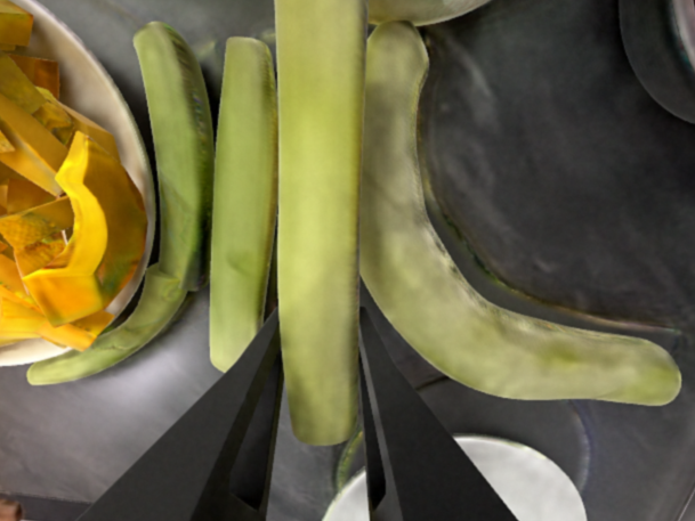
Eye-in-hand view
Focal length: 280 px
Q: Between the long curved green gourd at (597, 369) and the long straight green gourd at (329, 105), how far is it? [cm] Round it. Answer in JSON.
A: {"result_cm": 20}
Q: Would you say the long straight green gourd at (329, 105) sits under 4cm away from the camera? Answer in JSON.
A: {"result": false}
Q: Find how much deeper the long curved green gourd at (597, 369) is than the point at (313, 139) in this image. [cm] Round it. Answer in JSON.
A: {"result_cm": 8}
